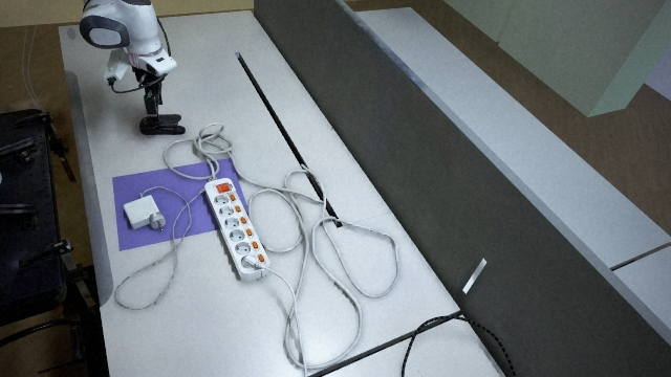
> How far away does the white power strip @ x=216, y=190 sit from the point where this was shot (inches)? Round it.
47 inches
> The white power adapter @ x=148, y=212 is less than 60 inches from camera, true?
yep
> Camera distance of the black gadget @ x=171, y=123 (inches)? Round it.
53 inches
> What's the camera depth reading for the spot at pixel x=610, y=286 (inches)? Round it.
28 inches
> Distance of the white power adapter @ x=148, y=212 relative to the black gadget @ x=171, y=123 (inches)? Round it.
13 inches
> How far is the spot at pixel x=118, y=69 from where the picture was taken (inches)? Round it.
45 inches
> Need depth of the thick power cord @ x=302, y=218 from the camera. I need it in inches. Round it.
48 inches
> More than 30 inches between the camera and the spot at pixel x=268, y=211?
yep
